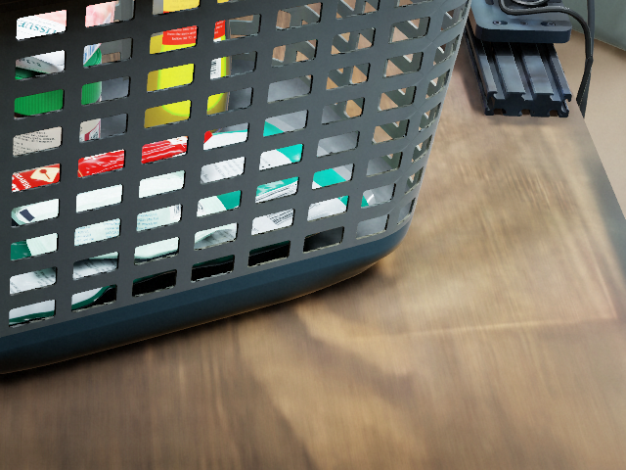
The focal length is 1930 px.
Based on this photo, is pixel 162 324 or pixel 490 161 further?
pixel 490 161

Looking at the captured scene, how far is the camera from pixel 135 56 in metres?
0.963

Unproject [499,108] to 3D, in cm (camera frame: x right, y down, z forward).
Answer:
(13.1, -8.9, 135.0)

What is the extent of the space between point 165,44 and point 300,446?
11.43 inches

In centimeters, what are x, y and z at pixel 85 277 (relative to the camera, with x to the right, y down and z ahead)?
(-12.2, 2.3, 103.7)

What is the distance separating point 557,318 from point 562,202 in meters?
0.131

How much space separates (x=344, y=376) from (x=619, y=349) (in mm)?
169

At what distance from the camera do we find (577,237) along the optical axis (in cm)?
123.4

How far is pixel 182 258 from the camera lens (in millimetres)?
1064

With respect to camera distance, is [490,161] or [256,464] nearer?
[256,464]

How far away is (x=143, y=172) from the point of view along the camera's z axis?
1.012 metres

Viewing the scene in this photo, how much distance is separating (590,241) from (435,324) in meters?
0.144

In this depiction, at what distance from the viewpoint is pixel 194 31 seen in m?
1.196

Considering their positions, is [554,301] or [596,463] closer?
[596,463]

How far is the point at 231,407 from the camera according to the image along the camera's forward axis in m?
1.066

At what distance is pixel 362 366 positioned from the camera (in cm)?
110.6

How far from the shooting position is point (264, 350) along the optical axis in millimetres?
1111
